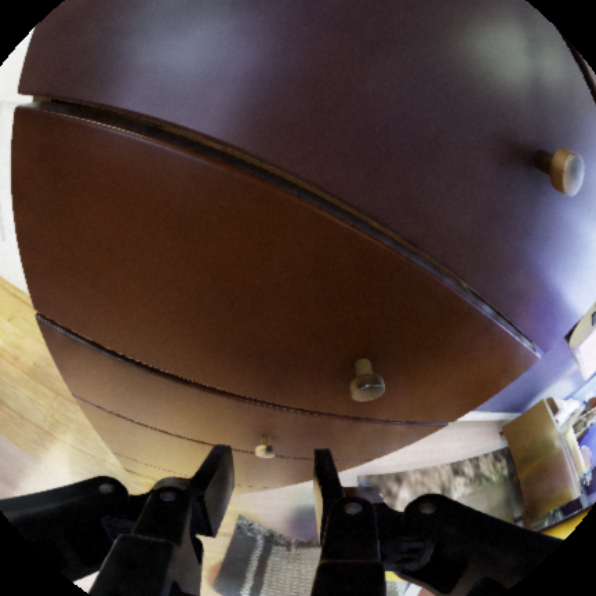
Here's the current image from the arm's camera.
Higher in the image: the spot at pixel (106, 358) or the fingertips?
The spot at pixel (106, 358) is higher in the image.
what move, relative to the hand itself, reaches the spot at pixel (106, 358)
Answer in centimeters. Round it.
About 10 cm left, 4 cm up and 2 cm forward.
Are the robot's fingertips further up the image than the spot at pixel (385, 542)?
Yep.
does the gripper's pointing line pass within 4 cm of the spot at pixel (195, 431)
Nope.
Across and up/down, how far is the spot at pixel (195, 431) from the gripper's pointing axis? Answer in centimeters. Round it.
The sideways and vertical offset from the gripper's axis to the spot at pixel (195, 431) is 7 cm left and 3 cm down.
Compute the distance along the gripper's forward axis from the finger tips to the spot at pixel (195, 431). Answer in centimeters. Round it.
Roughly 9 cm.
